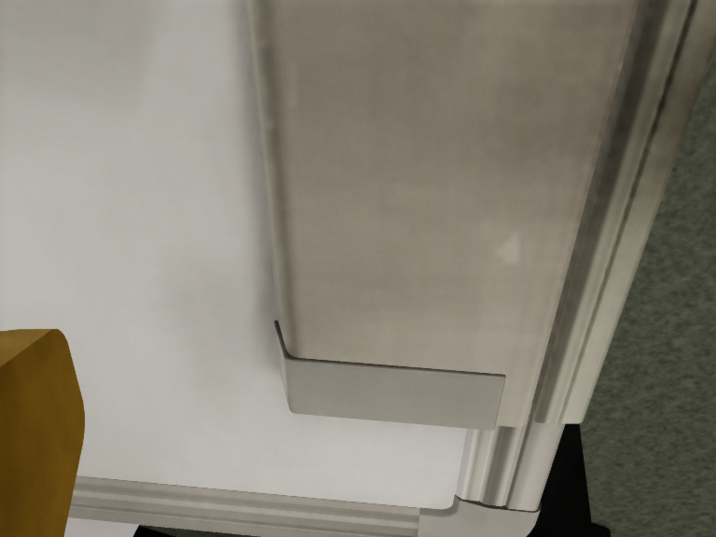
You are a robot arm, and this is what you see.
how far is the spot at (x=407, y=527) in front of gripper along the direction its pointing
about 4.8 cm
How far should the end effector advance along its axis to be level with the spot at (x=567, y=378)?
about 2.9 cm
teleop check: sideways distance from claw to the spot at (x=567, y=378)?
right 2.2 cm
Along the approach direction, how far must the gripper still advance to reach the spot at (x=614, y=117)?
about 2.1 cm
Is it a move to the right to line the TCP up with the spot at (x=614, y=117)?
yes
